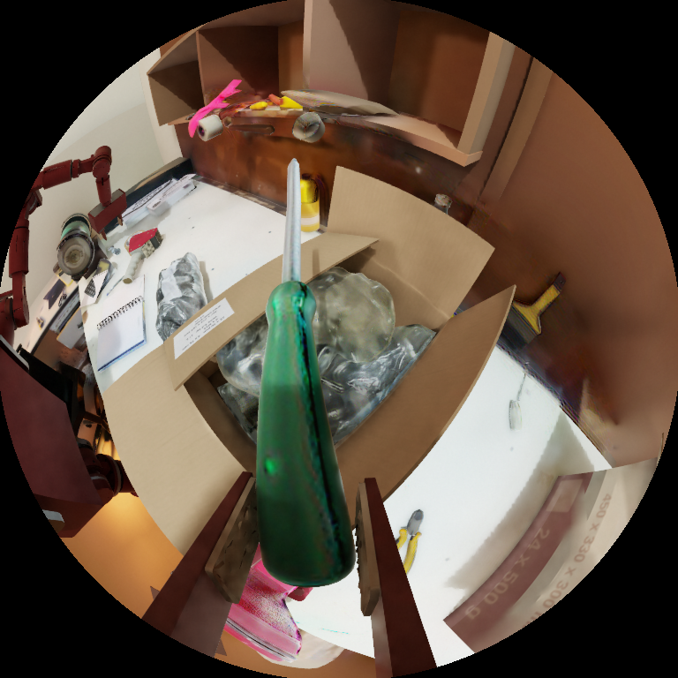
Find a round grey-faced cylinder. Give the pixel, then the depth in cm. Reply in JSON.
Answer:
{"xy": [88, 252], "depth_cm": 48.1}

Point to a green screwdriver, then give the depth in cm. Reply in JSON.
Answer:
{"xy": [286, 448], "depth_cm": 5.9}

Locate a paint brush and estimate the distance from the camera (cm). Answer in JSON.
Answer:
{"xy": [526, 327], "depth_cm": 42.9}

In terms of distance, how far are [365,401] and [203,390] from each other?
26.1 centimetres

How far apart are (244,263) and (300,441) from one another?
0.633 metres

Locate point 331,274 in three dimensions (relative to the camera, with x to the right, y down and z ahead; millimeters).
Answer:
(-13, -112, 403)

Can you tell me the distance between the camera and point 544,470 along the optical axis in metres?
0.362

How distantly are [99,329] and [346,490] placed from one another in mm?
800

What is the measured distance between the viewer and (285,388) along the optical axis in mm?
68

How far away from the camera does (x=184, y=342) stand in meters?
0.264

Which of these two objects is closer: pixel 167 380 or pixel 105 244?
pixel 167 380

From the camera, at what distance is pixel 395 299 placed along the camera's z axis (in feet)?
1.348

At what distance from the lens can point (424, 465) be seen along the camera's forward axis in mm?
384

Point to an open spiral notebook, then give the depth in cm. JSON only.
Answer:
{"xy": [112, 333], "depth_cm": 45.0}

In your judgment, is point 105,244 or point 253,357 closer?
point 253,357

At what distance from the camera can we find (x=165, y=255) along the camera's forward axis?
0.611 m

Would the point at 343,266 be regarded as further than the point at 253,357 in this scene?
Yes

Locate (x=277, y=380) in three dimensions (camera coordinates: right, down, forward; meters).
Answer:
(-0.019, 0.012, 0.069)

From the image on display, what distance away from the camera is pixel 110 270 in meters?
0.551

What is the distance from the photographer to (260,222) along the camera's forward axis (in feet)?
2.256

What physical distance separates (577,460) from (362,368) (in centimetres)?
72.0
